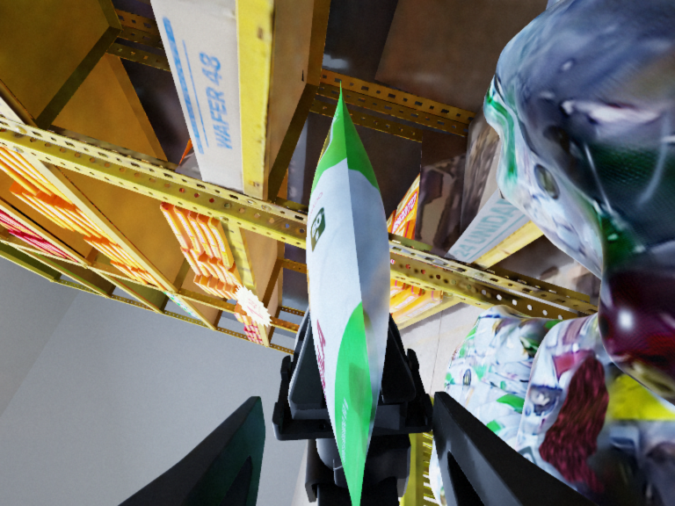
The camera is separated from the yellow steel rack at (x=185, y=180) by 539 mm.
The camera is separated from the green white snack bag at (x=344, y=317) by 100 mm.
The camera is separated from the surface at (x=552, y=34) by 199 mm.
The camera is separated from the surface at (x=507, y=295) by 562 mm.
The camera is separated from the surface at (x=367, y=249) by 118 mm.
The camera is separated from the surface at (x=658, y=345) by 165 mm.
